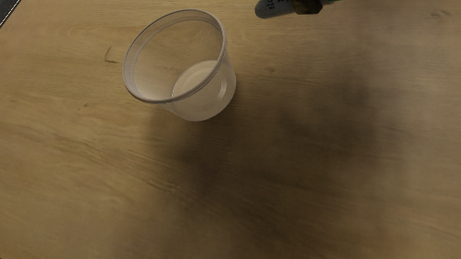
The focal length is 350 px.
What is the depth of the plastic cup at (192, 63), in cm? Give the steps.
Real size ~ 12.1 cm
Edge pixels: (133, 39), (235, 82)
Size in the image = sqrt((235 - 133)**2 + (82 - 39)**2) = 111 px
Distance = focal length * real size / size in the image = 350 * 12.1 / 111 = 38.2 cm
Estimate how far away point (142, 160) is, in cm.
39.5
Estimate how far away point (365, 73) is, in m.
0.361
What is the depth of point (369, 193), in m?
0.302
